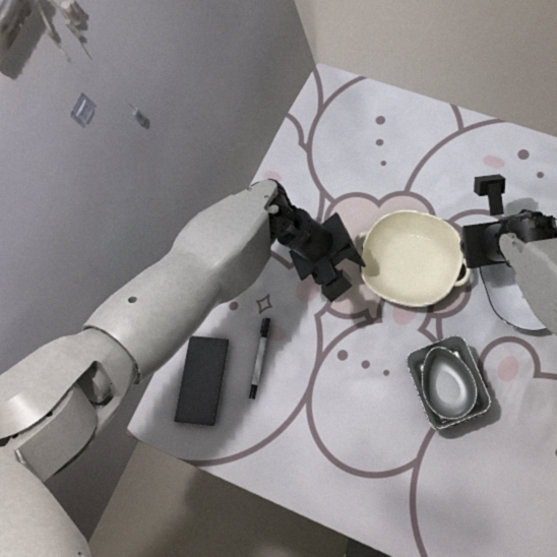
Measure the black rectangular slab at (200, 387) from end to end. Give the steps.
True span ~ 14.8 cm
Edge pixels: (194, 424), (209, 337)
Span in pixels = sqrt((209 - 194)**2 + (424 - 337)**2) = 88 px
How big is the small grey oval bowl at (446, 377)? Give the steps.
True span ~ 10.8 cm
Edge pixels: (449, 350), (449, 419)
Span in pixels = 419 - 350 = 69 px
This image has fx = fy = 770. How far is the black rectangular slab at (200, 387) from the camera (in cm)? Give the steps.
Depth = focal length * true span / span in pixels = 770 * 14.8 / 88 = 129.5 cm
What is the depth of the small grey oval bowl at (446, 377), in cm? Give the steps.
Depth = focal length * true span / span in pixels = 770 * 10.8 / 69 = 120.5 cm
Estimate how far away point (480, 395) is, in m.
1.24
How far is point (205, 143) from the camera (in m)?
1.84
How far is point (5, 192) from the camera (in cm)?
126.8
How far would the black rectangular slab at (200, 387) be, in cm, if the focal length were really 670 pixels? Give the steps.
Depth = focal length * true span / span in pixels = 670 * 14.8 / 88 = 112.7 cm
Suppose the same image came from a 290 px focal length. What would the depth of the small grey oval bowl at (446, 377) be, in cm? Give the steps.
Depth = focal length * true span / span in pixels = 290 * 10.8 / 69 = 45.4 cm
